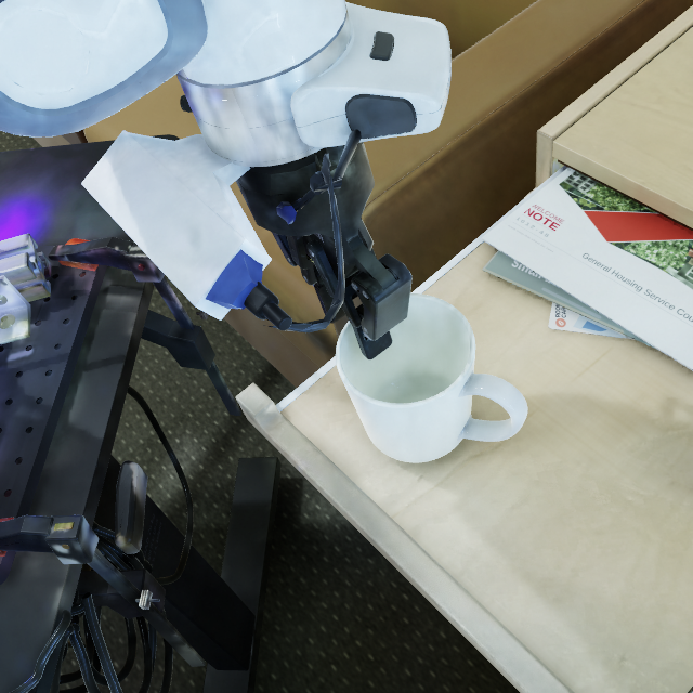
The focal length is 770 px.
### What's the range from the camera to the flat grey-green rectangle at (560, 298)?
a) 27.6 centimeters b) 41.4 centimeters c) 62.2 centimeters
c) 62.2 centimeters

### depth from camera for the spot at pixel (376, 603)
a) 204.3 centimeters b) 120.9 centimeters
b) 120.9 centimeters

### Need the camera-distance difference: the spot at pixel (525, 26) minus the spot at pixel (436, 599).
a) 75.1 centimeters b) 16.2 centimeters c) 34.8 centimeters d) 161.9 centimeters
c) 34.8 centimeters

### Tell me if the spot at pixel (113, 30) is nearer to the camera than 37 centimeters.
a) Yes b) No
a) Yes

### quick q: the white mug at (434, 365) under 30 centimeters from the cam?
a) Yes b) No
b) No

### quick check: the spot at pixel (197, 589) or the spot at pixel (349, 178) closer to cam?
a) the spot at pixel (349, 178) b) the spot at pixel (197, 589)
a) the spot at pixel (349, 178)

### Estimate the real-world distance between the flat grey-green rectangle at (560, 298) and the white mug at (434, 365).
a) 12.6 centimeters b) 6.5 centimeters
a) 12.6 centimeters

